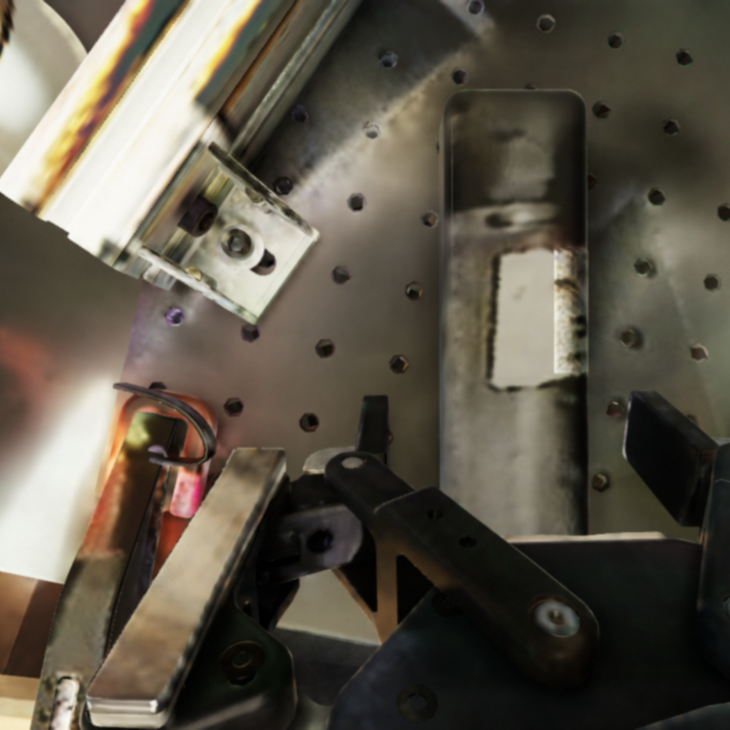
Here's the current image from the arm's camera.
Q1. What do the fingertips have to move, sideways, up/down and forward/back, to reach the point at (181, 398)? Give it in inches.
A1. 4.0 inches left, 0.1 inches up, 0.3 inches forward

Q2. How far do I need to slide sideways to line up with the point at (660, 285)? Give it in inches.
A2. 2.3 inches right

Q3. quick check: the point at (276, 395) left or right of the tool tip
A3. left

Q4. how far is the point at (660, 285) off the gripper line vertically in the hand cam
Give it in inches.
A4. 1.3 inches up

